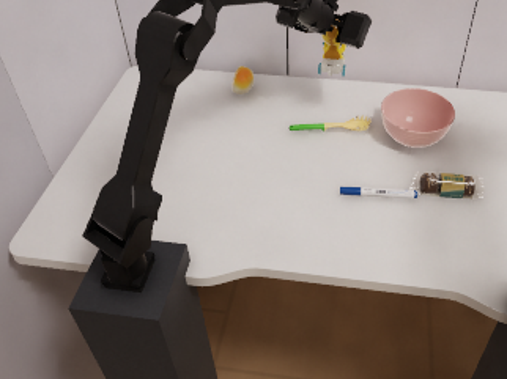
Of the chocolate snack pack at pixel (449, 191) and the pasta fork at pixel (356, 125), which has the smaller depth?
chocolate snack pack
Before the grasp: does the pink bowl at pixel (435, 117) fit within a 310 millimeters grip aperture?
Yes
Work out how far the pink bowl at pixel (435, 117) is from the camera's viewpoint. (Unit: millimetres) Number only.
1141
